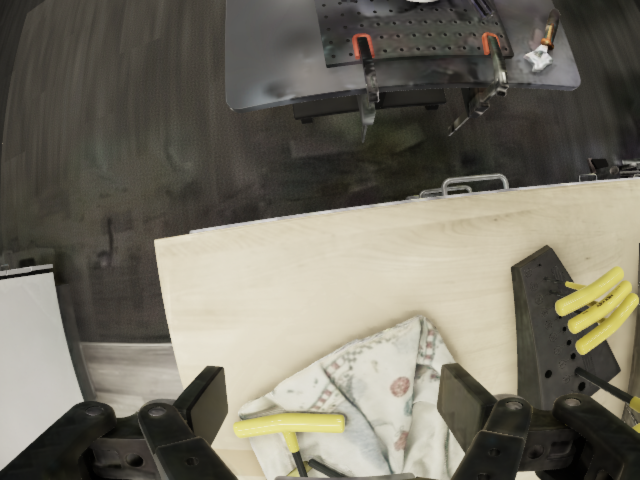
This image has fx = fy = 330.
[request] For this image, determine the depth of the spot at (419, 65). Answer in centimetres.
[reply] 42.8 centimetres
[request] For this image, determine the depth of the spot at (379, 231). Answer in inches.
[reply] 12.9 inches
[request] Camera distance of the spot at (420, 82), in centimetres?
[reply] 42.9 centimetres
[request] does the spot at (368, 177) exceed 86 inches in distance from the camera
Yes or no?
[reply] no
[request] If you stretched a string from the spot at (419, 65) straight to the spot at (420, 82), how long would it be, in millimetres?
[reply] 29 millimetres
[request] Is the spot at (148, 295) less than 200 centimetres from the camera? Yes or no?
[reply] yes
